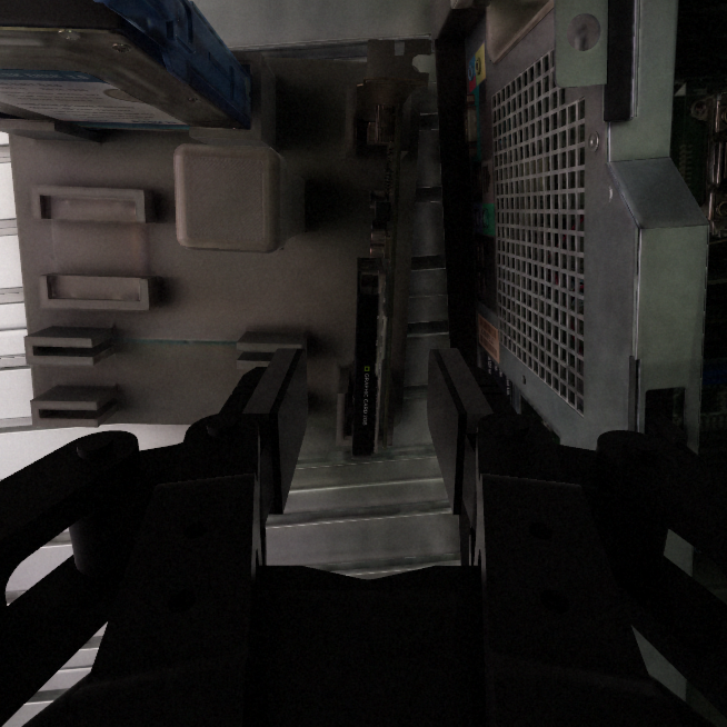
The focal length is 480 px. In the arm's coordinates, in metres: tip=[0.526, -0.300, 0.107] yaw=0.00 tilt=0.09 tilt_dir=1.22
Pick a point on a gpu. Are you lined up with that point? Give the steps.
Gpu: at (392, 71)
Where the gripper would land: (361, 319)
Offset right in the picture ≈ 0.009 m
Offset up in the picture ≈ 0.086 m
Picture right, in the arm's axes = (cos(yaw), sin(yaw)) = (cos(0.00), sin(0.00)) = (1.000, 0.000)
Picture up, in the arm's axes = (-sin(yaw), cos(yaw)) = (0.000, 1.000)
Move = offset right · picture right + offset up · picture up = 0.009 · (1.000, 0.000) + 0.086 · (0.000, 1.000) = (0.009, 0.086) m
Goal = tip + move = (0.526, -0.300) + (0.009, 0.086) = (0.535, -0.214) m
Length of the move = √(0.009² + 0.086²) = 0.086 m
Lined up (within 0.02 m)? 0.086 ≥ 0.02, so no
